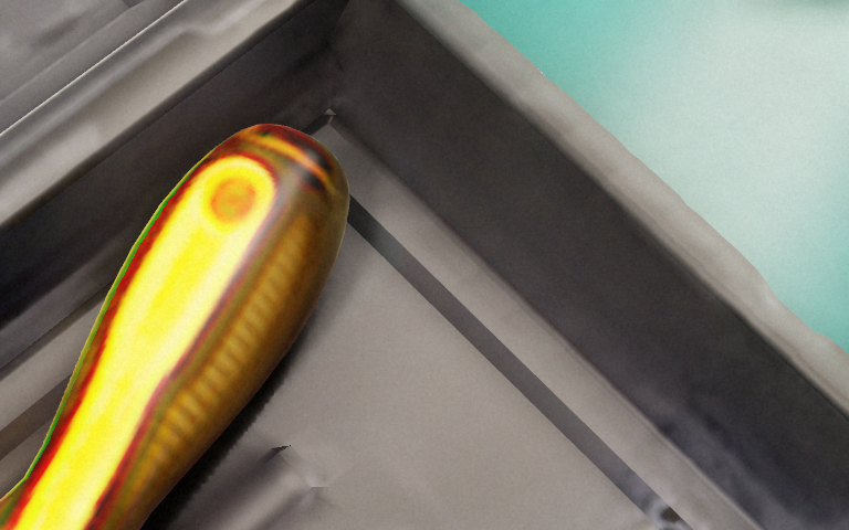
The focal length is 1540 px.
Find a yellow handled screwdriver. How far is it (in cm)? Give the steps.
Position in the image: (127, 390)
Endpoints: (104, 301), (255, 394)
Size in pixels = sqrt((255 - 104)^2 + (394 - 301)^2) = 177 px
True size ≈ 3.1 cm
Depth = focal length * true size / size in pixels = 1540 * 3.1 / 177 = 27.0 cm
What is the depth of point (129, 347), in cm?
26.1
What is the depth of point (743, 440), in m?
0.279
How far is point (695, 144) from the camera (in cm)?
32.6
